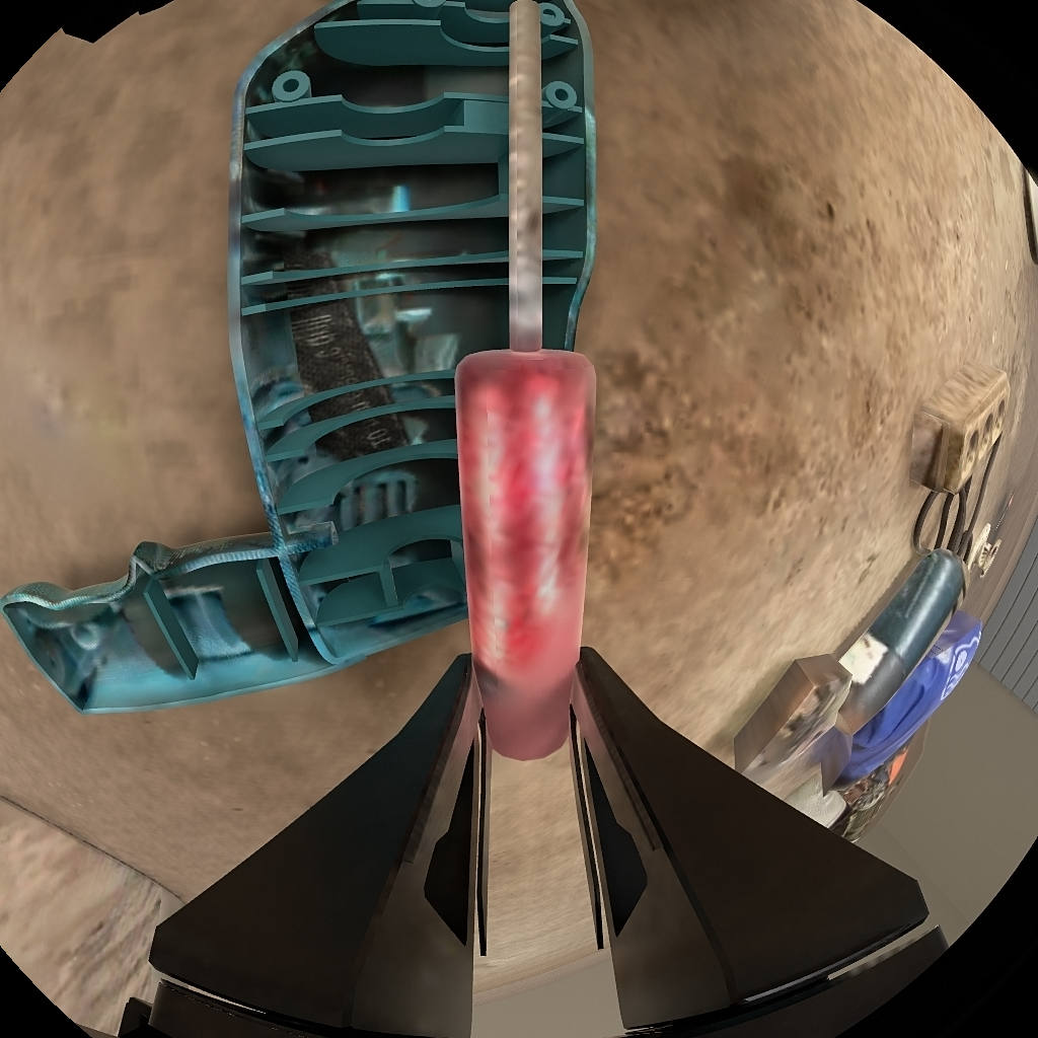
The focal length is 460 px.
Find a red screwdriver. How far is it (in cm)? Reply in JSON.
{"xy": [542, 432], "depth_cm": 6.3}
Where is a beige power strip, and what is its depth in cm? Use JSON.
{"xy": [976, 404], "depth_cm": 20.1}
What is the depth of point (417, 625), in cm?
11.7
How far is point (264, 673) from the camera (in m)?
0.109
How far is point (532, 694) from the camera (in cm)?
8.3
